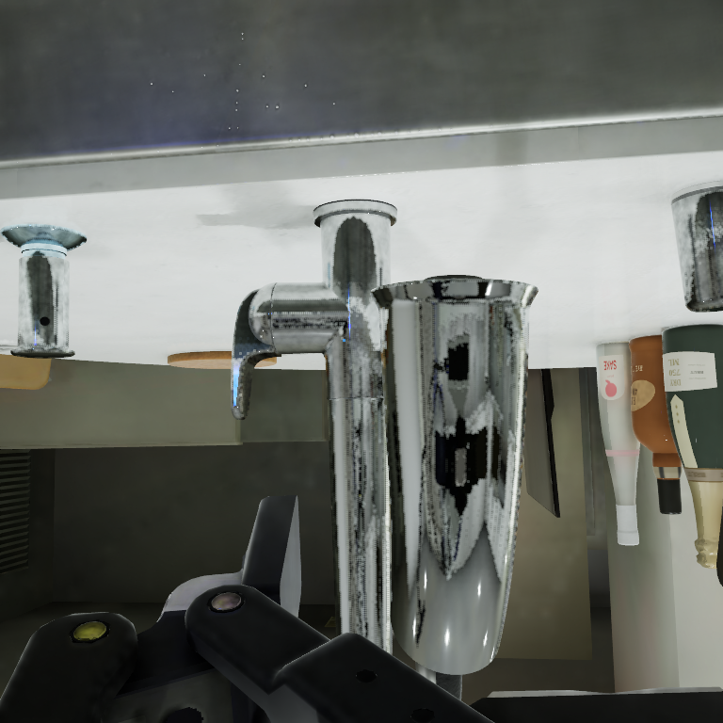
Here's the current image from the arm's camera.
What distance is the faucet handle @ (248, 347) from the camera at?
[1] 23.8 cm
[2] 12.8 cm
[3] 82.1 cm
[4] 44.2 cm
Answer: [4] 44.2 cm
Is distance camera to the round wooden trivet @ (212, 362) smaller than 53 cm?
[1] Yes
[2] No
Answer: [2] No
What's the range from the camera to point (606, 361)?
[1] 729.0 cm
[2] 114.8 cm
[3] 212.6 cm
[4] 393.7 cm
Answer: [2] 114.8 cm
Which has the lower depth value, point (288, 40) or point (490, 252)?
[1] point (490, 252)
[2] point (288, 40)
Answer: [2] point (288, 40)
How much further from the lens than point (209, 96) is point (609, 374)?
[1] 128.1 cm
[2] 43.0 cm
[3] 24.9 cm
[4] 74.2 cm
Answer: [4] 74.2 cm
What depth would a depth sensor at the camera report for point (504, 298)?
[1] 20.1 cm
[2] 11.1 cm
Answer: [1] 20.1 cm
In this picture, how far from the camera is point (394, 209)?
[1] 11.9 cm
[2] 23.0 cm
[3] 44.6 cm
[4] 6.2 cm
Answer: [3] 44.6 cm
